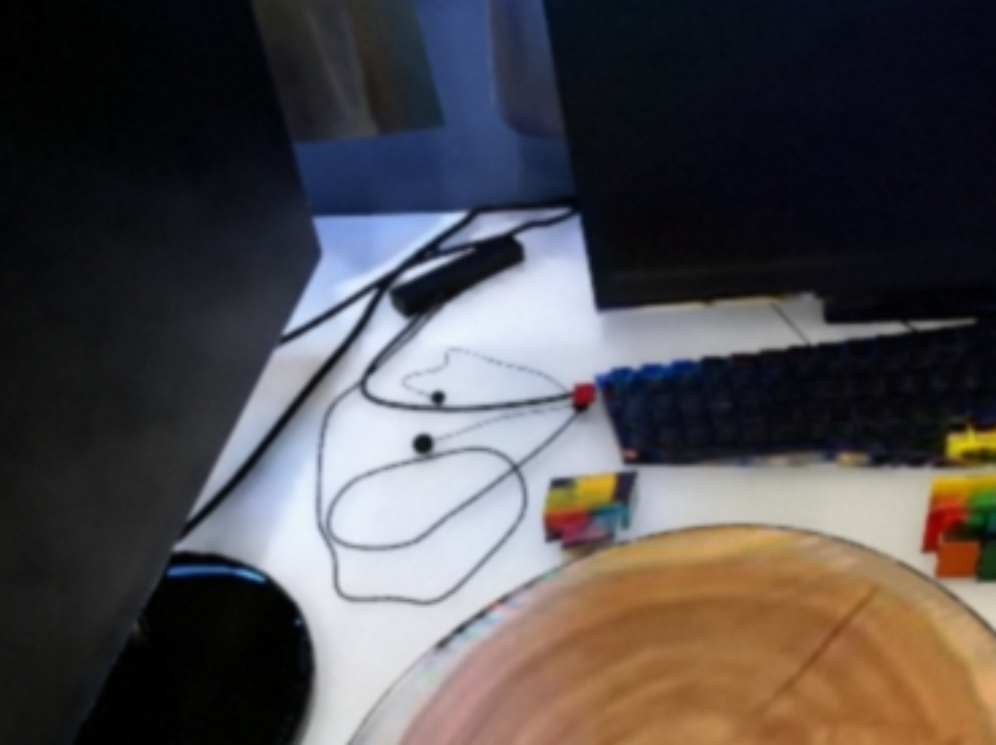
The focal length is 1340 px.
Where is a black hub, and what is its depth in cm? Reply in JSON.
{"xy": [408, 306], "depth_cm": 95.8}
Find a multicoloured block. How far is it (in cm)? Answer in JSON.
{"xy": [973, 500], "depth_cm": 78.2}
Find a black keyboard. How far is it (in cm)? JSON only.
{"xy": [867, 387], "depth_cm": 87.9}
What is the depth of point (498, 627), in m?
0.689
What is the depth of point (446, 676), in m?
0.665
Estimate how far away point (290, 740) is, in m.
0.704
